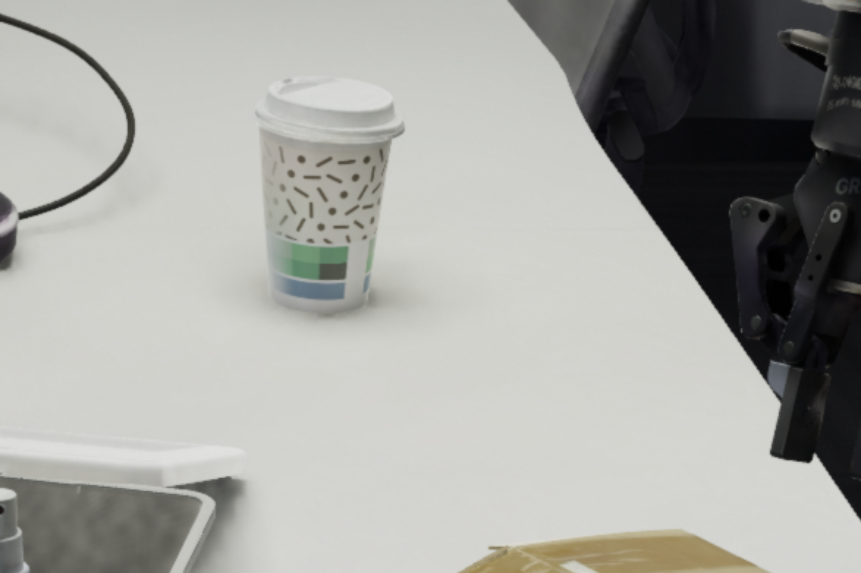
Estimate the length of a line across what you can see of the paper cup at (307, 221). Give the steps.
True span ≈ 6.9 cm
Opposite edges: (264, 217), (378, 229)
Span in pixels = √((378 - 264)² + (229 - 217)²) = 115 px
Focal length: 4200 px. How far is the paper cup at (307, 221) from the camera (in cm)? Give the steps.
Distance from the camera = focal length × true span / span in pixels = 4200 × 6.9 / 115 = 252.0 cm
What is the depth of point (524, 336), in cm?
253.6
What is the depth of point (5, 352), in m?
2.43
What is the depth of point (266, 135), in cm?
250.4
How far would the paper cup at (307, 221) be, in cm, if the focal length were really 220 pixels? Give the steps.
Distance from the camera = focal length × true span / span in pixels = 220 × 6.9 / 115 = 13.2 cm
